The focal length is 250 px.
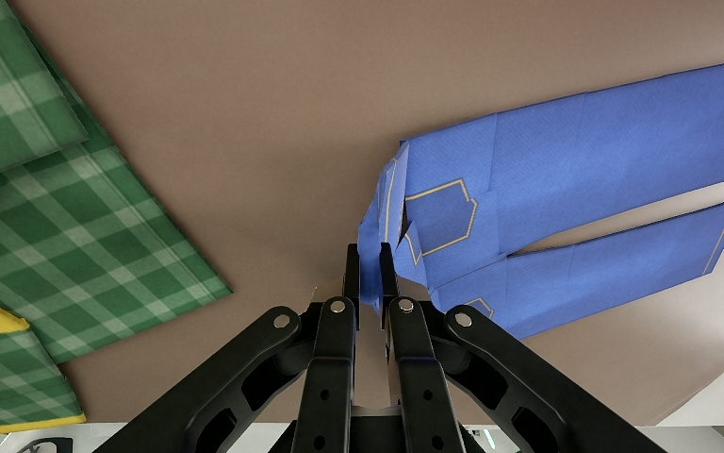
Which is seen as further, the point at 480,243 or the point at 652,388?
the point at 652,388

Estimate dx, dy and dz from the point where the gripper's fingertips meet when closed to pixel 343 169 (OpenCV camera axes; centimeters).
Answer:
(-1.9, -6.4, 7.0)

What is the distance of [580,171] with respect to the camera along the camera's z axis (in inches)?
9.35

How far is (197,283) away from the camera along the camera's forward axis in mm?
216

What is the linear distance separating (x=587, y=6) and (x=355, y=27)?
176 millimetres

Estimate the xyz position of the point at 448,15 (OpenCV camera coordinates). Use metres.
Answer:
(0.059, -0.145, 0.169)

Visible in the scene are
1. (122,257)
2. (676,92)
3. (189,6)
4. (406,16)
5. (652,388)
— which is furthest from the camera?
(652,388)

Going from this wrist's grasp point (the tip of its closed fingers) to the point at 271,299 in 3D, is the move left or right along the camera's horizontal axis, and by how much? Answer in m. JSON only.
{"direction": "left", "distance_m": 0.093}

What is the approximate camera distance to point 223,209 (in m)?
0.198

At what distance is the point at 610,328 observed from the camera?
37.9 cm

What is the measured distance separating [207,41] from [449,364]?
8.53 inches

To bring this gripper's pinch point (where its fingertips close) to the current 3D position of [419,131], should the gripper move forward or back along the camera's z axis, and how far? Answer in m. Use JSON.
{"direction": "forward", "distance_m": 0.068}

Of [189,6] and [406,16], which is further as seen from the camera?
[406,16]

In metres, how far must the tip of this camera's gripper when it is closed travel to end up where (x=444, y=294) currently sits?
0.174

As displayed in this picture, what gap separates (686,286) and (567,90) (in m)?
0.406

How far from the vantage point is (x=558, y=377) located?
0.065 m

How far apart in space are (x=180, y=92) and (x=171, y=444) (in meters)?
0.189

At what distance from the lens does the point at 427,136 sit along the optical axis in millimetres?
182

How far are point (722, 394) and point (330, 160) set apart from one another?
1096 millimetres

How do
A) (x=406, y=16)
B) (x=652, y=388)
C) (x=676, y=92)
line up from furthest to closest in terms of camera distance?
(x=652, y=388), (x=676, y=92), (x=406, y=16)

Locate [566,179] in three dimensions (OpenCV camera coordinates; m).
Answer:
(0.199, -0.045, 0.239)

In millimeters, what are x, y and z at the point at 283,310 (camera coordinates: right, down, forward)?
(-27, 29, 85)

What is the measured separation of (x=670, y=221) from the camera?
0.291 meters

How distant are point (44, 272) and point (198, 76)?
0.635ft

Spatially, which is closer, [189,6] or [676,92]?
[189,6]

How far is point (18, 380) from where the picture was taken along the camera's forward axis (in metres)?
0.221

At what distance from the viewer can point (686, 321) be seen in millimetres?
411
